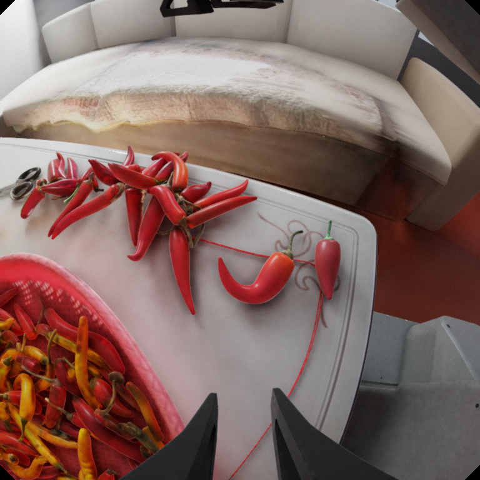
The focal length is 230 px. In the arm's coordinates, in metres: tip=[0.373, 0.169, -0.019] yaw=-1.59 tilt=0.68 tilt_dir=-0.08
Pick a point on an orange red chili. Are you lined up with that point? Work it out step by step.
Orange red chili: pixel (273, 282)
Spot straight below the gripper: (238, 380)
Gap right in the image ≈ 0.028 m
Gap up in the image ≈ 0.078 m
Image right, in the arm's axes = (cos(yaw), sin(yaw)) = (cos(-1.59), sin(-1.59)) = (-0.019, -1.000)
Image up, in the arm's axes = (-sin(yaw), cos(yaw)) = (1.000, -0.019)
Move = gap right × image right + gap up × image up = 0.028 × (-0.019, -1.000) + 0.078 × (1.000, -0.019) = (0.077, -0.029) m
Goal = tip + move = (0.373, 0.169) + (0.077, -0.029) = (0.450, 0.140) m
Distance to move = √(0.077² + (-0.029)²) = 0.082 m
Lined up (within 0.02 m)? 0.082 ≥ 0.02, so no
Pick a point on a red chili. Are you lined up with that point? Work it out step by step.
Red chili: pixel (105, 346)
Spot straight below the gripper: (238, 380)
Gap right in the image ≈ -0.102 m
Gap up in the image ≈ 0.018 m
Image right, in the arm's axes = (cos(yaw), sin(yaw)) = (cos(-1.59), sin(-1.59)) = (-0.019, -1.000)
Image up, in the arm's axes = (-sin(yaw), cos(yaw)) = (1.000, -0.019)
Move = gap right × image right + gap up × image up = -0.102 × (-0.019, -1.000) + 0.018 × (1.000, -0.019) = (0.020, 0.102) m
Goal = tip + move = (0.373, 0.169) + (0.020, 0.102) = (0.393, 0.271) m
Distance to move = √(0.020² + 0.102²) = 0.104 m
Lined up (within 0.02 m)? 0.104 ≥ 0.02, so no
